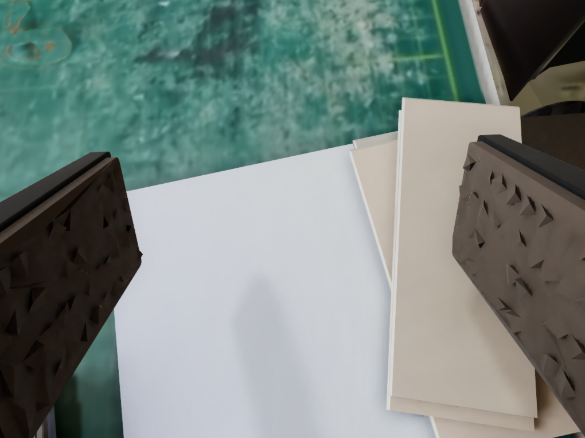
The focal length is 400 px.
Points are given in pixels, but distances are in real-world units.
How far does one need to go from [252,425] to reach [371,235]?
7.1cm

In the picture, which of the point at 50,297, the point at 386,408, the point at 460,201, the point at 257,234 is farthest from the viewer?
the point at 257,234

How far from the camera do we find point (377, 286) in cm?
13.3

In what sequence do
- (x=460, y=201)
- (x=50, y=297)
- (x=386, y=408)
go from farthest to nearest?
(x=386, y=408) → (x=460, y=201) → (x=50, y=297)

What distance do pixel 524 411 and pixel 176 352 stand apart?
0.335 ft

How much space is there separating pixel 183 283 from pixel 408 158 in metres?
0.09

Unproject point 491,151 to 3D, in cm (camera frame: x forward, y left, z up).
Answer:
(7.1, -3.4, 1.2)

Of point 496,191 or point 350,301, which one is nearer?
point 496,191

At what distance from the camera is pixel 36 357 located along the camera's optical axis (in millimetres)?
50

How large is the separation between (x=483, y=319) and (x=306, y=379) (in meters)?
0.06

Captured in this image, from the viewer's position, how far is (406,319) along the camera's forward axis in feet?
0.40

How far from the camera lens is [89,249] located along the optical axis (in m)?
0.07

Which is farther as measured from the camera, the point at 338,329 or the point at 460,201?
the point at 338,329

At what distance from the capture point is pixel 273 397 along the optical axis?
12.3 cm

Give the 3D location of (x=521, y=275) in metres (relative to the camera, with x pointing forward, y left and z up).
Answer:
(0.061, -0.034, -0.008)

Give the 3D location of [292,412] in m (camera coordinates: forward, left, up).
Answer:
(0.122, 0.000, -0.059)

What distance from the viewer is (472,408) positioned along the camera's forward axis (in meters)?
0.12

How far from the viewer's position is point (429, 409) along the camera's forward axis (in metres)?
0.12

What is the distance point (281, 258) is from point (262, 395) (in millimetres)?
43

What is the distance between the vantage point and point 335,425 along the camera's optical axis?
120 millimetres

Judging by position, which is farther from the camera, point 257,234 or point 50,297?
point 257,234

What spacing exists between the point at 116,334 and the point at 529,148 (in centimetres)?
12.4

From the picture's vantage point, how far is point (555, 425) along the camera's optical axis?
0.12 metres
